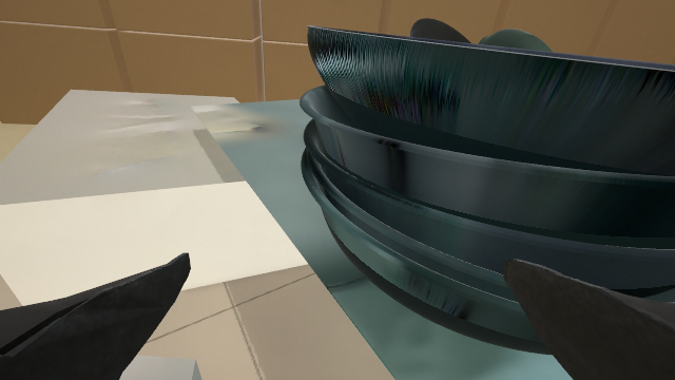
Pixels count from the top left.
How far back from the lens is the wok at <500, 316>?

0.142m

Q: distance between the wok at <500, 316> and the spot at <102, 228>?

0.552m

how far apart the spot at <13, 196> and the spot at <437, 301>

0.580m

Let me know the depth of the spot at <324, 96>.

0.276m

What's the distance to the spot at <31, 272> from the camera position?

0.449m

Find the distance between the spot at <31, 272> and the spot at <661, 335>.

0.676m

How far does the spot at <437, 301> lie from the point of view of this shot?

0.158m

